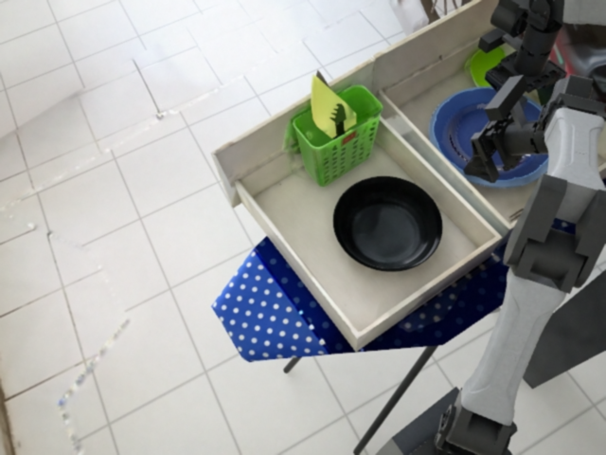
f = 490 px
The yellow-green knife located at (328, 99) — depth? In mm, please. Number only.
910
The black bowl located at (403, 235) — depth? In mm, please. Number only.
943
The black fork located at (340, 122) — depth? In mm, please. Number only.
946
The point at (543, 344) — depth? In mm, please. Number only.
1438
